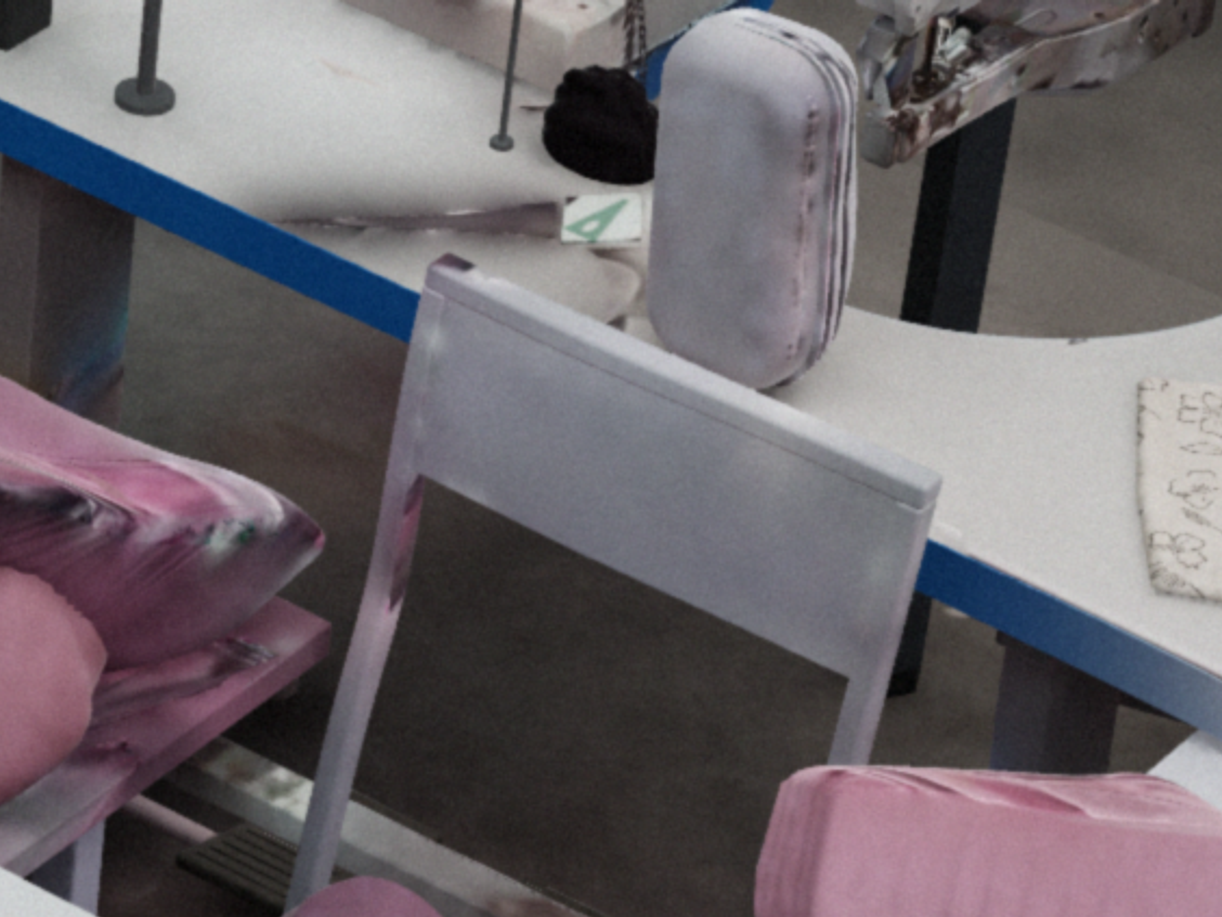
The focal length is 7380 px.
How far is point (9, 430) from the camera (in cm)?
445.1
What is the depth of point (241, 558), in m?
4.437
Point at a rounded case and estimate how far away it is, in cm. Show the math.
Pixel: (735, 79)
Opposite edges: (652, 191), (855, 207)
Span in the image = sqrt((855 - 652)^2 + (207 - 191)^2) = 204 px
Actual span: about 12.4 cm
Depth = focal length * actual span / span in the image = 7380 * 12.4 / 204 = 448.6 cm
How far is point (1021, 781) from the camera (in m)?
4.148
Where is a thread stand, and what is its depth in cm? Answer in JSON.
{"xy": [152, 92], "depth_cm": 476.9}
